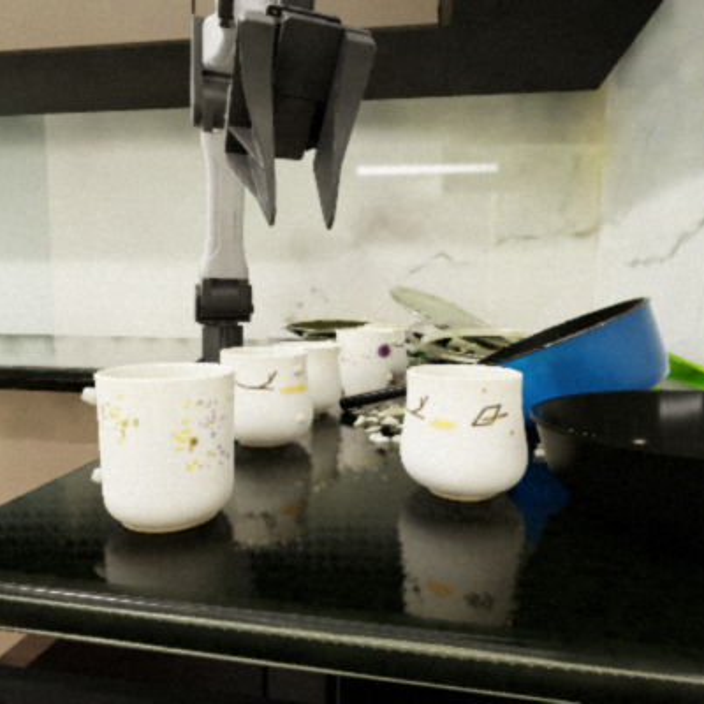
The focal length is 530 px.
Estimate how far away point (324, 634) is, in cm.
18.0
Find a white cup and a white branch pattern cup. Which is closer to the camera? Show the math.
White cup: at (185, 414), depth ≈ 23.7 cm
White branch pattern cup: at (465, 449), depth ≈ 27.1 cm
Compare the depths: 23.7 < 27.1
Answer: white cup
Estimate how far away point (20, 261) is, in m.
1.47
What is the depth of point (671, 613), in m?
0.19
